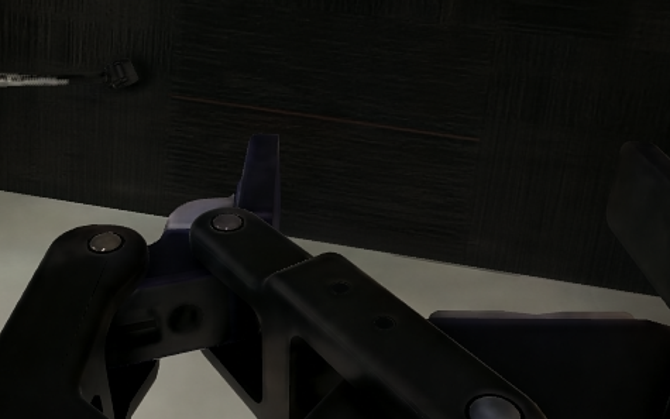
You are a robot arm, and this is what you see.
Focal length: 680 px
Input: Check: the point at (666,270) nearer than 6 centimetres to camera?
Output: No
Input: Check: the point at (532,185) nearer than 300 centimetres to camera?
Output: Yes
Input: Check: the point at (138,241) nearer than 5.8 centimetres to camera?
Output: No
